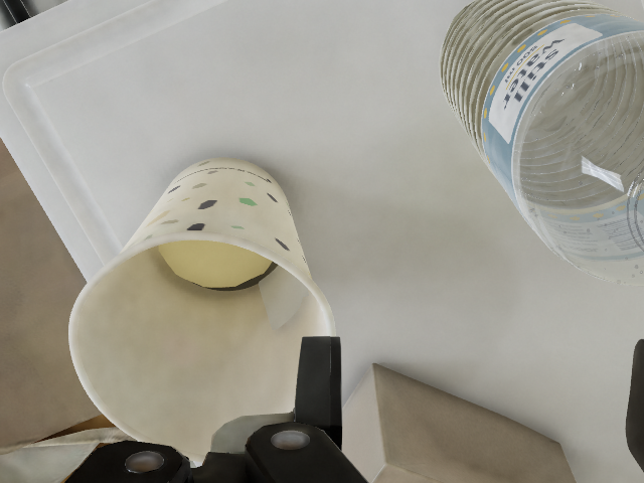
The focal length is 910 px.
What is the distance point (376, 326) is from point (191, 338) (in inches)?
3.77

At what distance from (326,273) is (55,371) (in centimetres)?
25.4

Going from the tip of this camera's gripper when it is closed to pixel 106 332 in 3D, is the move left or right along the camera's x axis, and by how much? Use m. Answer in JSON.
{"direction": "left", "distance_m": 0.107}

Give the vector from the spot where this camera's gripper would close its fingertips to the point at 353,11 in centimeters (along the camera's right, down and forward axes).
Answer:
(-1.7, -11.8, 19.7)

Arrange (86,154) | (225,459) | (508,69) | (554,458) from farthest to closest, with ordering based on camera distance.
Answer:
(554,458) → (86,154) → (508,69) → (225,459)

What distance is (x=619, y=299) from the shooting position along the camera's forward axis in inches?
16.79

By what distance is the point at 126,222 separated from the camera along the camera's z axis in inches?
15.76

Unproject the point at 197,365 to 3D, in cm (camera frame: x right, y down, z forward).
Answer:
(-4.9, 4.9, 36.0)

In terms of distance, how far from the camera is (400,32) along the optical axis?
1.219ft

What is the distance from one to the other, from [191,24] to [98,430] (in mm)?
356

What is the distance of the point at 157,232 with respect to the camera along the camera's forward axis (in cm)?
29.8

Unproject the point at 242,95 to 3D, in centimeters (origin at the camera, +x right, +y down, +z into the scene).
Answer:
(-3.3, -6.1, 37.9)

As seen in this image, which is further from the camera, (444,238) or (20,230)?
(20,230)

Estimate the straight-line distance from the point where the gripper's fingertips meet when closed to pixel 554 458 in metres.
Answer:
0.295

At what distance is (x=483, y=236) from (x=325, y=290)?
0.075m

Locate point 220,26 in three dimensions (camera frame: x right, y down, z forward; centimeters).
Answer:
(-4.1, -8.7, 36.7)

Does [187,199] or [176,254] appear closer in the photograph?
[187,199]

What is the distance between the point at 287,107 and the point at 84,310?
0.131 m

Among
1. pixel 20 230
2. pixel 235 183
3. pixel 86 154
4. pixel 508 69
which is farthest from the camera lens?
pixel 20 230

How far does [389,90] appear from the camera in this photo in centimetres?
38.1

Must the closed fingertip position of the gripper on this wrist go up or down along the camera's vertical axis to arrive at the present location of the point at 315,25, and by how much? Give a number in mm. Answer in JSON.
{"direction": "up", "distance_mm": 113}

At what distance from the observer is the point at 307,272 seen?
312mm

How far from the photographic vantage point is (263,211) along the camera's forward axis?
1.093 feet

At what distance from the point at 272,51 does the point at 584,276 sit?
17.6 cm

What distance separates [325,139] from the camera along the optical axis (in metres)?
0.389

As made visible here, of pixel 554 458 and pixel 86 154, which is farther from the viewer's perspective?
pixel 554 458

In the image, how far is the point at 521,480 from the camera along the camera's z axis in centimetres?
41.9
